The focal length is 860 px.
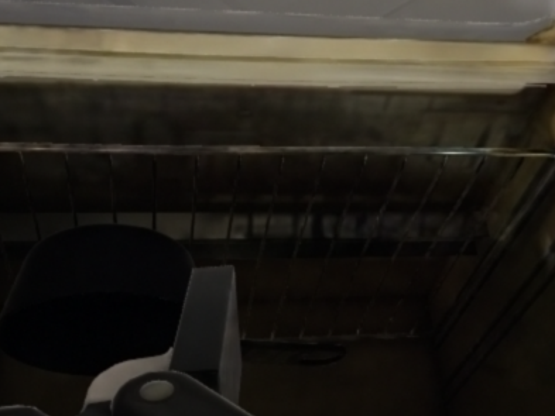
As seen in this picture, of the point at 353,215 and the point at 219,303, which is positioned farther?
the point at 353,215

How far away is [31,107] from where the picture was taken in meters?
0.36

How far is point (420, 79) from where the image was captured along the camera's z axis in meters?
0.36

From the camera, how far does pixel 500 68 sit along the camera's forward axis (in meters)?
0.36

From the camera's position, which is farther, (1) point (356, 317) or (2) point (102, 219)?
(1) point (356, 317)

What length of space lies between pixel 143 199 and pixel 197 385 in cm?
31.0

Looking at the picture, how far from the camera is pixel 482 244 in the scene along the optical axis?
1.452 feet

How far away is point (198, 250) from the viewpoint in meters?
0.43

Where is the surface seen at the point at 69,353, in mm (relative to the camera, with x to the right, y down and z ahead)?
(-97, 68, 413)

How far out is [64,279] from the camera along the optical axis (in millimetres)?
348

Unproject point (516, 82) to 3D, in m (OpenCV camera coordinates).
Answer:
(0.102, -0.054, 0.363)

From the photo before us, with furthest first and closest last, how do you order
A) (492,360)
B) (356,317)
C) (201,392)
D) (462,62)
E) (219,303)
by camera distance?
(356,317)
(492,360)
(462,62)
(219,303)
(201,392)

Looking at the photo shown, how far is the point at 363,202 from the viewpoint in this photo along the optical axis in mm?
436

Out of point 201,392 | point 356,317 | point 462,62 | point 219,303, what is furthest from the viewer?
point 356,317

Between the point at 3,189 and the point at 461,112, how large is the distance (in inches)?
8.31

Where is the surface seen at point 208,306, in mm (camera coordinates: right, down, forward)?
(-11, 16, 141)

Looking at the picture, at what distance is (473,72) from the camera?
1.176ft

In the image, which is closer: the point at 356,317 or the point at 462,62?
the point at 462,62

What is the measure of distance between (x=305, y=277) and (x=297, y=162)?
0.12 m

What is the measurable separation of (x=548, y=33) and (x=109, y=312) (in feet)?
0.79

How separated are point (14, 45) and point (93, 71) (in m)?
0.03

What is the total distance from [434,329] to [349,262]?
69mm

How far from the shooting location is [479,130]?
39.0 centimetres
